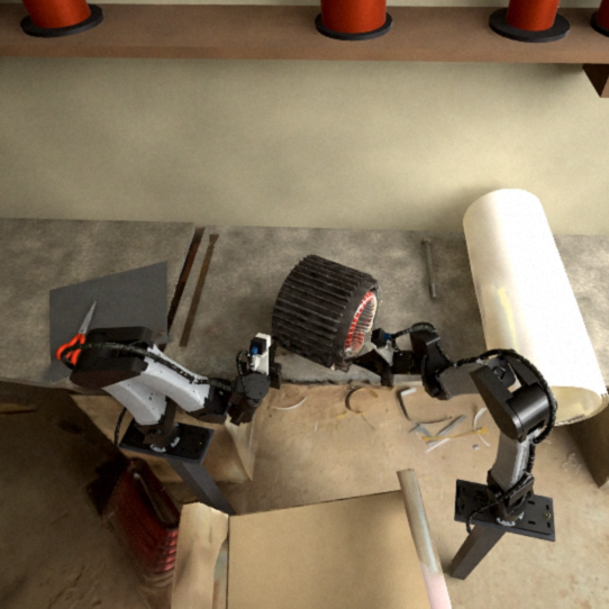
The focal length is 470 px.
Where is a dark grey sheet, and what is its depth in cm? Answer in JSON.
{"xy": [115, 300], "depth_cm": 141.6}
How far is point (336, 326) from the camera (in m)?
1.106
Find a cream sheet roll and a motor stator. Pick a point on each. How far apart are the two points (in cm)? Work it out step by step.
Cream sheet roll: at (511, 227), depth ≈ 130.0 cm
Motor stator: at (319, 299), depth ≈ 112.8 cm
Offset across the image ≈ 54.3 cm
Depth offset = 130.0 − 112.8 = 17.2 cm
Straight-line distance = √(offset across the image² + depth offset²) = √(54.3² + 17.2²) = 57.0 cm
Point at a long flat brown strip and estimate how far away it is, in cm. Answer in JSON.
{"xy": [209, 250], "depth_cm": 157.1}
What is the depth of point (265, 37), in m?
1.000
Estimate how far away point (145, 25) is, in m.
1.048
